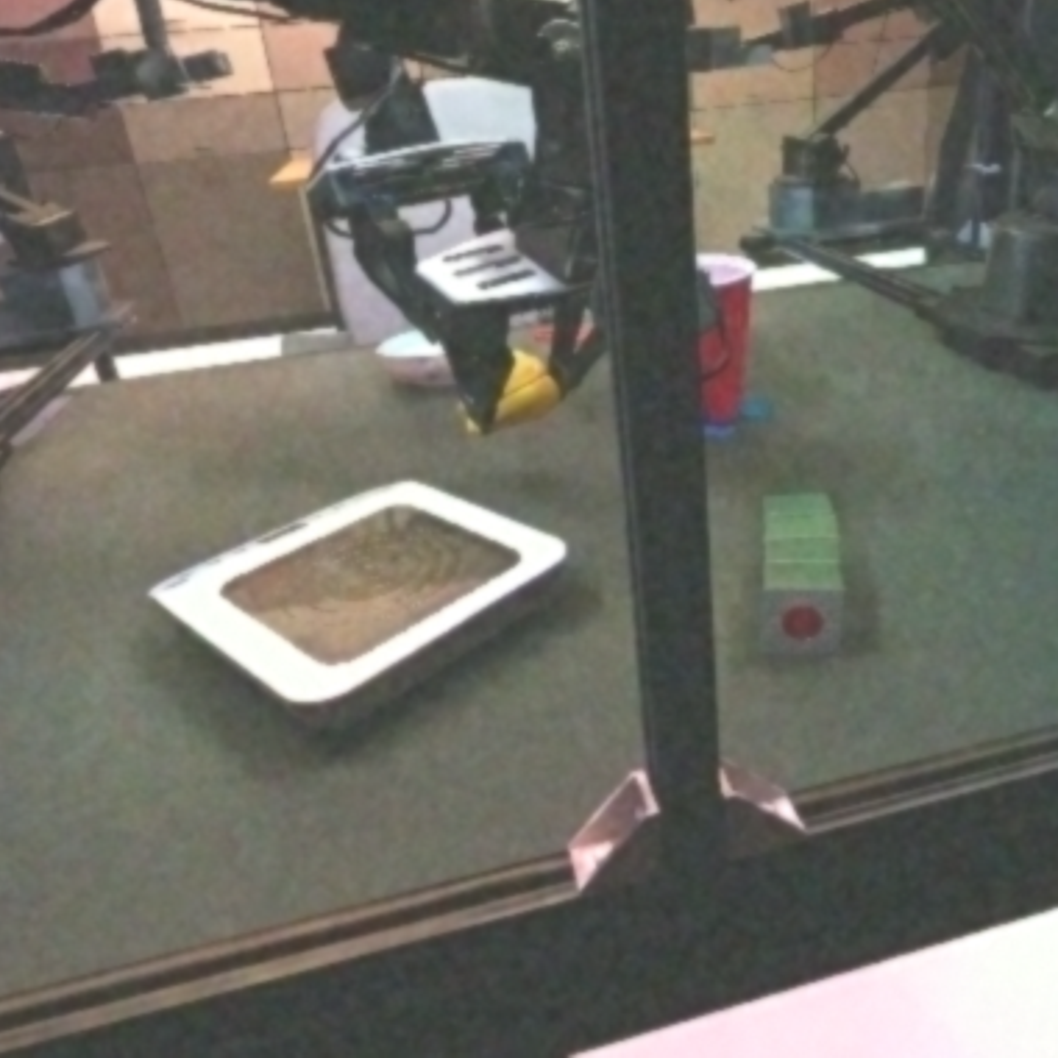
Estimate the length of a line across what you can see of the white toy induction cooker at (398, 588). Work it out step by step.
Real span ≈ 15.7 cm
Edges: (229, 665), (531, 528)
Span in the image = sqrt((531 - 229)^2 + (665 - 528)^2) = 332 px
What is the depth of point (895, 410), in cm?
67.6
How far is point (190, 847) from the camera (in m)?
0.34
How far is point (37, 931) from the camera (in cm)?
31.0
